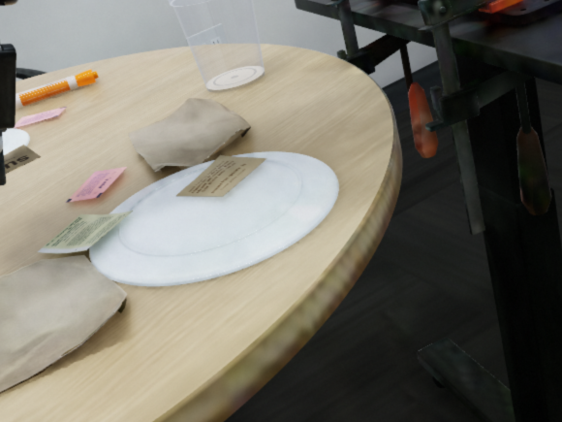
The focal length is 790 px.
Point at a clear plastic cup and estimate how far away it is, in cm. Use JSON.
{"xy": [208, 34], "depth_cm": 80.2}
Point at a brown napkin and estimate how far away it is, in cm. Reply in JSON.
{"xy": [64, 289], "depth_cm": 53.8}
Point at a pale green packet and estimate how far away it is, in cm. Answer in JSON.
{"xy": [78, 237], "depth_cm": 59.3}
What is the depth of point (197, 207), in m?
0.576
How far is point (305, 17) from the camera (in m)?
2.293
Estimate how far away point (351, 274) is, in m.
0.494
